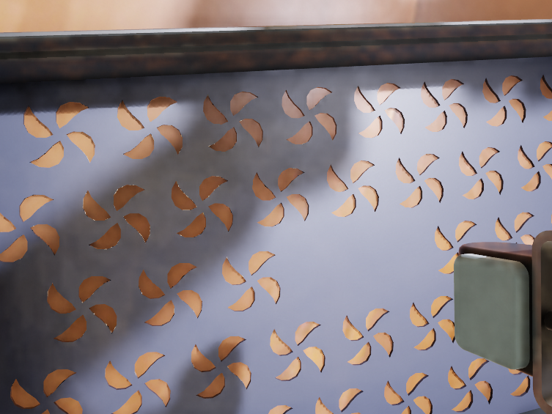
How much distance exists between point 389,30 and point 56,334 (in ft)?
0.592

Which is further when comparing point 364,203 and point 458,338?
point 364,203

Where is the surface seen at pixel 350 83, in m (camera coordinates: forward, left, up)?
(0.232, -0.035, 0.059)

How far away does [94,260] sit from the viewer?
20.3 cm

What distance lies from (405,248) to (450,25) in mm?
104

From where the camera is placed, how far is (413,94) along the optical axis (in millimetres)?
241

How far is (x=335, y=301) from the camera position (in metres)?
0.232

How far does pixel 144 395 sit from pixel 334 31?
168 millimetres

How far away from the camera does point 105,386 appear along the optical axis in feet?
0.675

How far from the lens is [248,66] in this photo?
0.211m

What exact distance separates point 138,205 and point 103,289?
0.038m

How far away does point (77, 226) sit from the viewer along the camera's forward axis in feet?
0.660

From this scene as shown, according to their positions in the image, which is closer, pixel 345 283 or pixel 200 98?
pixel 200 98

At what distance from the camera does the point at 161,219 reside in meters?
0.210

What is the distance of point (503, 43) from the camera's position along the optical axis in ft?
0.738

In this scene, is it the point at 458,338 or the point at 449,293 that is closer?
the point at 458,338

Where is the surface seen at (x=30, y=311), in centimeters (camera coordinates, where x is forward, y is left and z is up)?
(19.7, 9.9, -4.2)
